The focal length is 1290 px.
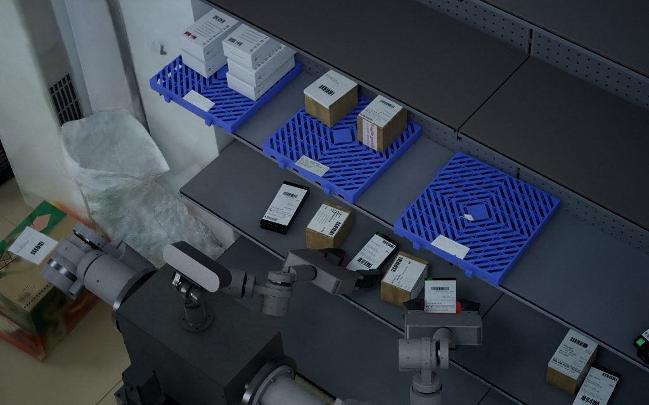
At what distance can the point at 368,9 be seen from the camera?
303.0 cm

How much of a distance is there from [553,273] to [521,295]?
0.337 feet

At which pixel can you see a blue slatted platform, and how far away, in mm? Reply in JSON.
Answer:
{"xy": [315, 174], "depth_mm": 3270}

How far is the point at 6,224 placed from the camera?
15.321ft

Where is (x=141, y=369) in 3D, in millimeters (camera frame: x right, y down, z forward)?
(-379, 346, 2662)

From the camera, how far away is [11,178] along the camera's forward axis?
15.755 feet

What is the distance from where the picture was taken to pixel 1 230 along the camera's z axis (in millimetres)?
4654

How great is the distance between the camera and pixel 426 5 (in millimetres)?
3028

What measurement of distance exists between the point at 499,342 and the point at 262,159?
0.97 m

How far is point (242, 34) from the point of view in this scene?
339.4 centimetres

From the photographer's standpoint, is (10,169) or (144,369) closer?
(144,369)

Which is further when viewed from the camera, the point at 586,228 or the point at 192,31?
the point at 192,31

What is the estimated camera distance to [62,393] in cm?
420.4

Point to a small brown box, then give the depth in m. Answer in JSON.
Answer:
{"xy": [329, 104], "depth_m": 3.315}

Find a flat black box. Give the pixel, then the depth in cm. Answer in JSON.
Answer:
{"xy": [282, 219], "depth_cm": 377.3}

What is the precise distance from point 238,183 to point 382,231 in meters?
0.47

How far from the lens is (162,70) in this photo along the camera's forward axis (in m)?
3.54

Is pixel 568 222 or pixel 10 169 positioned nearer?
pixel 568 222

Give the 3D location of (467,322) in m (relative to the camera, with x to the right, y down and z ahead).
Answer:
(0.327, 0.275, 2.953)

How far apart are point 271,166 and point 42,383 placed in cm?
107.8
